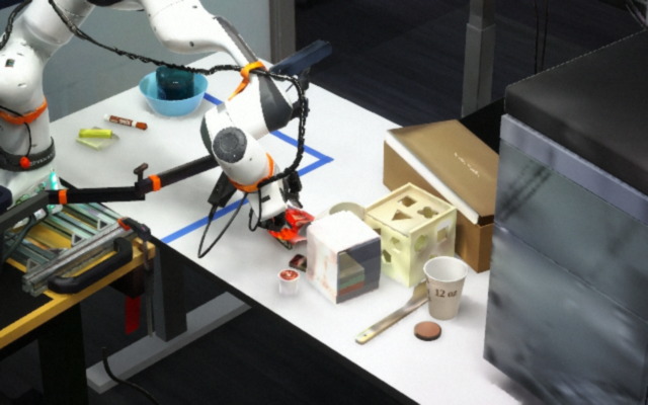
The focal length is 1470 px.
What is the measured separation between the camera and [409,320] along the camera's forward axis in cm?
303.4

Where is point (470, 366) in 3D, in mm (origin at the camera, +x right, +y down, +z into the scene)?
(289, 323, 2909)

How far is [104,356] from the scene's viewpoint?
125.39 inches

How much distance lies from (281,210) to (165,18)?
17.37 inches

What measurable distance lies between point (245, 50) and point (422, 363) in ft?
2.330

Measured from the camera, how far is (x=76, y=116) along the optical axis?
147.86 inches

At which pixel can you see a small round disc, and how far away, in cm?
[430, 334], 298.0 cm

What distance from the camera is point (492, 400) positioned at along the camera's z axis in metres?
2.822

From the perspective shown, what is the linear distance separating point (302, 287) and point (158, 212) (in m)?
0.444

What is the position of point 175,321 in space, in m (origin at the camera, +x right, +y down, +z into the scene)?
(-0.417, 0.334, 4.142)

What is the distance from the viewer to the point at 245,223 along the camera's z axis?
334.1cm

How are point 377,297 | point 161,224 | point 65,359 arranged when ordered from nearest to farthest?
point 377,297 < point 161,224 < point 65,359

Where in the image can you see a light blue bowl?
(150, 88)

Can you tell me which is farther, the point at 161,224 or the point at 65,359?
the point at 65,359

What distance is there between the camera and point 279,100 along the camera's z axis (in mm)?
2851

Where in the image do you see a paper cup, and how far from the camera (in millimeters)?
[448, 273], 3049 millimeters

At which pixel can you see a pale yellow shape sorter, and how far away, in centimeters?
(382, 217), 312.4 centimeters

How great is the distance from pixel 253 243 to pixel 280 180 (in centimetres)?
39.2

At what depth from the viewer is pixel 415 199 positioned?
10.440 feet

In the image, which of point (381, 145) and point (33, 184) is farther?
point (381, 145)

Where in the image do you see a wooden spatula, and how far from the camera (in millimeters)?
(384, 325), 3003 millimeters

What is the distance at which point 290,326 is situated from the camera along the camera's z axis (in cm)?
303.7

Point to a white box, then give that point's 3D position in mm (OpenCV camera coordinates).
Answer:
(365,267), at (85, 135, 3057)
